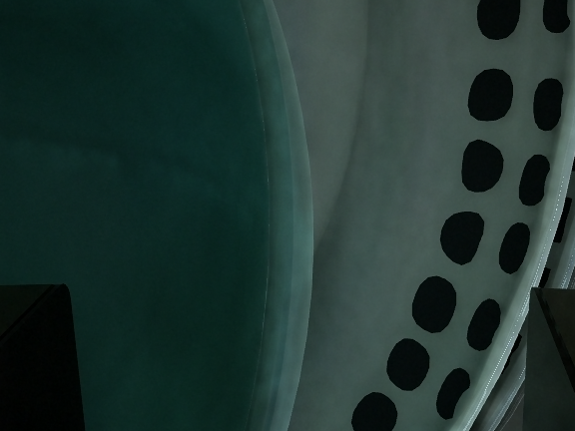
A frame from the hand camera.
The approach-axis offset between the TCP and the spot at pixel (221,360) is 5.5 cm.
The axial distance from the jaws to the spot at pixel (135,272) is 7.5 cm.
The separation between the fingertips and the spot at pixel (162,369) measures 7.7 cm.
The sideways correction needed to align the end effector with the spot at pixel (135,272) is 3.7 cm to the left.
